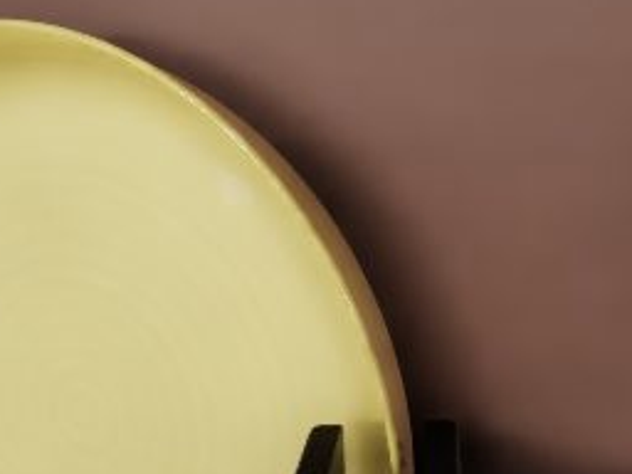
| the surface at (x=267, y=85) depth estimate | 16.7 centimetres |
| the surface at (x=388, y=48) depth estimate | 15.2 centimetres |
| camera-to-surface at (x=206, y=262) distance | 17.9 centimetres |
